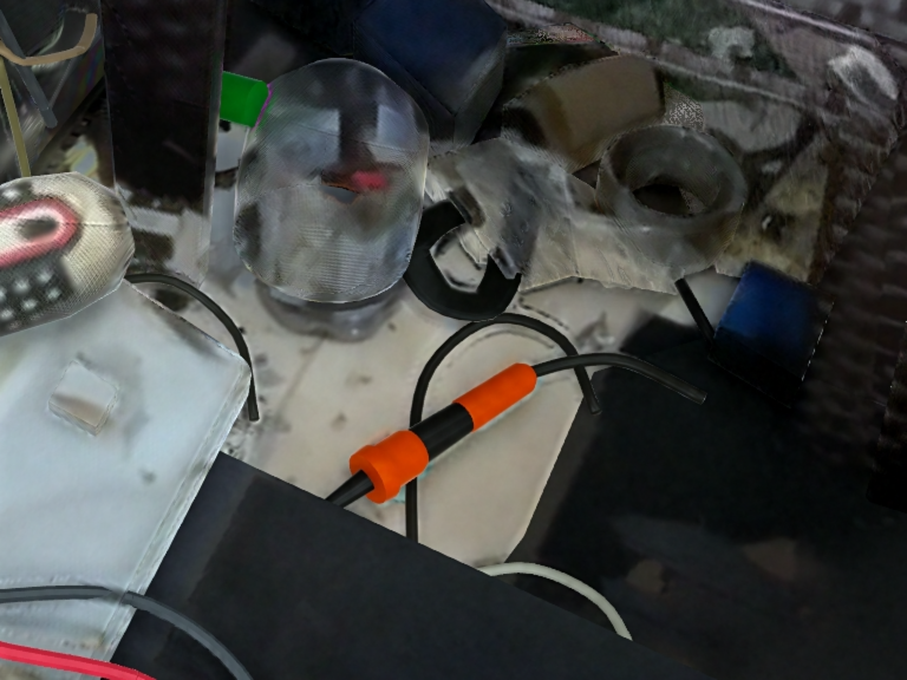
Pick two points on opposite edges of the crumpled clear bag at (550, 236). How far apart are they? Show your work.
Actual size: about 15.0 cm
Endpoints: (433, 155), (627, 289)
Size in pixels = sqrt((627 - 433)^2 + (289 - 155)^2) = 236 px
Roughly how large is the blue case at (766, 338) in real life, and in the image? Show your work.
Actual size: about 7.4 cm
Endpoints: (747, 382), (795, 277)
Size in pixels = sqrt((795 - 747)^2 + (382 - 277)^2) = 115 px
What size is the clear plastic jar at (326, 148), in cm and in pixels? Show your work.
Actual size: about 14.3 cm
Endpoints: (317, 61), (343, 302)
Size in pixels = sqrt((343 - 317)^2 + (302 - 61)^2) = 242 px
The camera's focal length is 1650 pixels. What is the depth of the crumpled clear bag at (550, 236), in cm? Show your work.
Distance = focal length * actual size / size in pixels = 1650 * 15.0 / 236 = 104.9 cm
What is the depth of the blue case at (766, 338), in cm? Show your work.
Distance = focal length * actual size / size in pixels = 1650 * 7.4 / 115 = 106.2 cm
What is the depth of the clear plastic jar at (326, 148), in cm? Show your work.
Distance = focal length * actual size / size in pixels = 1650 * 14.3 / 242 = 97.5 cm
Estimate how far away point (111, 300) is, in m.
0.47
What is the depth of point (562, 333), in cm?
102.0
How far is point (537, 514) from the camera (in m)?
0.94
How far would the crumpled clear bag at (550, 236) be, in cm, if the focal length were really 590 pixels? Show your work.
Distance = focal length * actual size / size in pixels = 590 * 15.0 / 236 = 37.5 cm
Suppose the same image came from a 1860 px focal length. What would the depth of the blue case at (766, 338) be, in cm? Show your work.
Distance = focal length * actual size / size in pixels = 1860 * 7.4 / 115 = 119.7 cm
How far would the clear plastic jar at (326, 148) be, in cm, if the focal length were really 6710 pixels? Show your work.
Distance = focal length * actual size / size in pixels = 6710 * 14.3 / 242 = 396.5 cm
